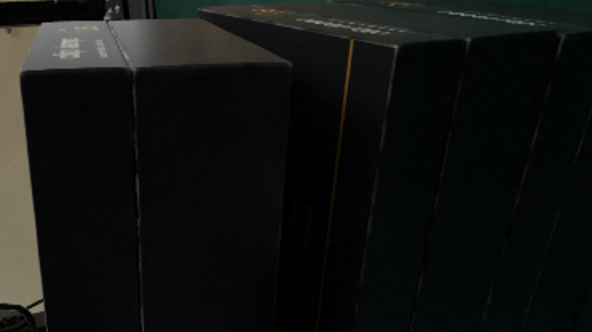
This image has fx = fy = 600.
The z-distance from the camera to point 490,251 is 181 mm.
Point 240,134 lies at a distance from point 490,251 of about 93 mm.
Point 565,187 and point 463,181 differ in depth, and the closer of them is point 463,181.
